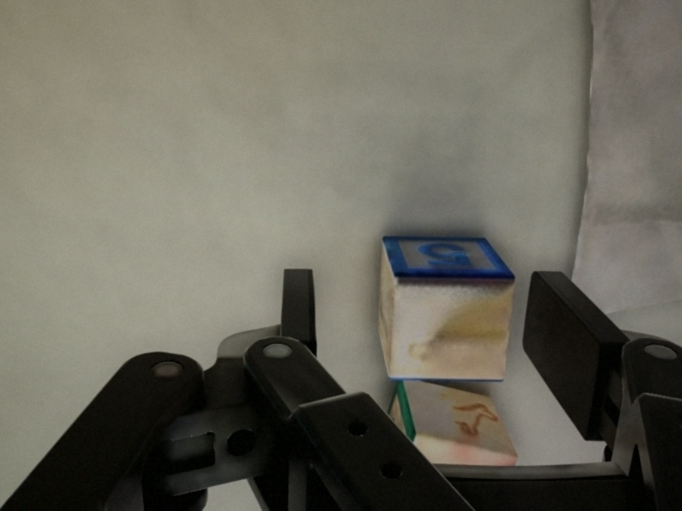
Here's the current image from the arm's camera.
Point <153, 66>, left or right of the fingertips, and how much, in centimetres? 6.6 centimeters to the left
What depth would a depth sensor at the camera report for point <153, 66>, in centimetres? Roughly 17.1 centimeters
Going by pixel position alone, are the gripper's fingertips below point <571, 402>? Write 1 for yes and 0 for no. 0
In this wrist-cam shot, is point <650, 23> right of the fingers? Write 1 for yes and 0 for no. 1
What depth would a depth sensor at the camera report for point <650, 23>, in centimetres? Roughly 16.4 centimeters
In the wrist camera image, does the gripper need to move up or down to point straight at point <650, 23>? Up
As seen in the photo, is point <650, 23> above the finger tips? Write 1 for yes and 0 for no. 1
